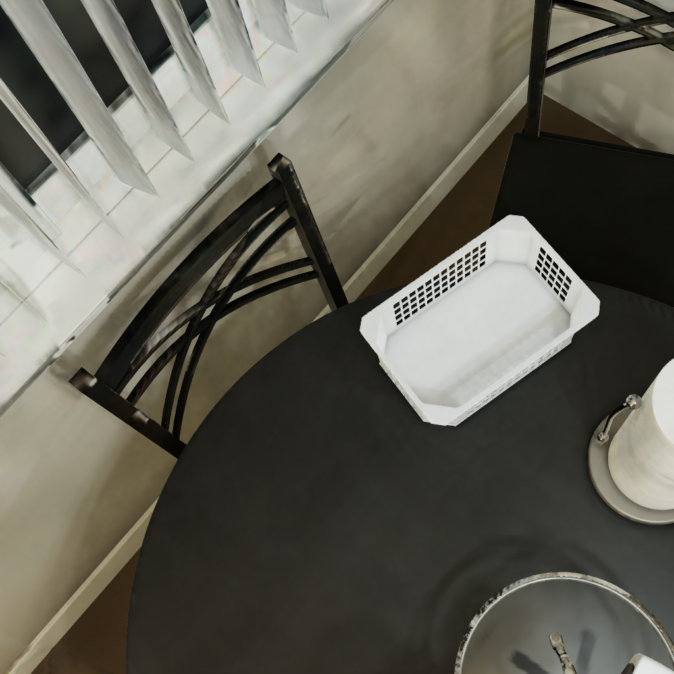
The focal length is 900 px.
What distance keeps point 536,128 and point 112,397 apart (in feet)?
3.237

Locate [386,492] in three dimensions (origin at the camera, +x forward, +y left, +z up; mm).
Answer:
(1269, -70, -219)

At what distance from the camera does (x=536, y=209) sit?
1735 millimetres

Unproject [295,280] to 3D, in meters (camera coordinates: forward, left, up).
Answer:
(1.556, 0.072, 0.097)

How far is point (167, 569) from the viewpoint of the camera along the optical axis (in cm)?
126.7

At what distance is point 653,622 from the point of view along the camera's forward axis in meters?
1.012

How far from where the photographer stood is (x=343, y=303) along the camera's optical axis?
1663 mm

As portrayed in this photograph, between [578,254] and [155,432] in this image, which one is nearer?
[155,432]

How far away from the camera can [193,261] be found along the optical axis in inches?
51.84

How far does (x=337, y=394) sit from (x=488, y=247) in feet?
1.004

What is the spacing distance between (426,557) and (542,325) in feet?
1.234

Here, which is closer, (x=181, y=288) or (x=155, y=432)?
(x=181, y=288)

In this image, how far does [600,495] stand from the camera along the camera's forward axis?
4.033 ft

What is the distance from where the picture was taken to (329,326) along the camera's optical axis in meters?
1.363

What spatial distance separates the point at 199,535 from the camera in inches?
50.32

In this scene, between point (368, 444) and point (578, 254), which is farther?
point (578, 254)

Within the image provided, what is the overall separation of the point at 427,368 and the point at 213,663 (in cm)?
50.5
